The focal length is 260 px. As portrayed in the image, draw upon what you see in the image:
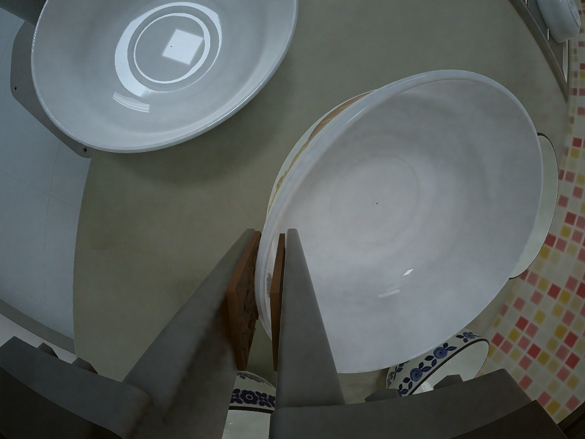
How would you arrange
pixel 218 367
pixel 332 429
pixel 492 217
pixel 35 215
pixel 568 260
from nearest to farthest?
pixel 332 429 < pixel 218 367 < pixel 492 217 < pixel 568 260 < pixel 35 215

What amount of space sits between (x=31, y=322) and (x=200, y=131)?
5.516 ft

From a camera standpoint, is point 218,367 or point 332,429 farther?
point 218,367

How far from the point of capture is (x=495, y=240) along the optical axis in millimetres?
119

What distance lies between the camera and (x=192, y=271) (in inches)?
7.40

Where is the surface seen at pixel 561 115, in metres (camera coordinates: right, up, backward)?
(0.501, 0.194, -0.267)

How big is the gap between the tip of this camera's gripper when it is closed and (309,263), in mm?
44

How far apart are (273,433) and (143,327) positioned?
0.231 m

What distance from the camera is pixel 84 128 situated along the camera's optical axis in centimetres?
9.6

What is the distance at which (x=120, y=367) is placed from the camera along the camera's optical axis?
0.646 ft

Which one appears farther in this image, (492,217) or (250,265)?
(492,217)

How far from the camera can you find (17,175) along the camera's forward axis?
677mm

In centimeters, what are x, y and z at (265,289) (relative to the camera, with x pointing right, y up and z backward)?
(-0.9, -2.3, -8.2)

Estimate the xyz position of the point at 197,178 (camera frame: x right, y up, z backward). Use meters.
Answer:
(-0.065, 0.029, -0.170)

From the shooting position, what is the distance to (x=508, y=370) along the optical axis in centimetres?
27.9

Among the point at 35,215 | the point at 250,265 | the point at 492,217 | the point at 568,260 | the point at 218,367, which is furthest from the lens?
the point at 35,215

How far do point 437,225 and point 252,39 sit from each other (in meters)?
0.168

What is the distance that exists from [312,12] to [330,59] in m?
0.042

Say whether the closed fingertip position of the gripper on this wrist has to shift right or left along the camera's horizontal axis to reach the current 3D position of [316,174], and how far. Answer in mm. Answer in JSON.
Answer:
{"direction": "right", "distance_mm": 19}

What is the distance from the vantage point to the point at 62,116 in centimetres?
8.6

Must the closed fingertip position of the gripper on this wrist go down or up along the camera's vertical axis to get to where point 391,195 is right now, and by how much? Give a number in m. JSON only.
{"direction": "up", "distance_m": 0.030}

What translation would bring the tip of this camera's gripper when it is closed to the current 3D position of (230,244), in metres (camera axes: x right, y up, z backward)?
(-0.038, -0.002, -0.087)

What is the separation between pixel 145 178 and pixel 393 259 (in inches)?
6.96

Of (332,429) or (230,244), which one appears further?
(230,244)

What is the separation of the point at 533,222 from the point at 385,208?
87 mm

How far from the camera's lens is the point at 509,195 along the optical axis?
10.4cm

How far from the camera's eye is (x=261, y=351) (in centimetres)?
22.8
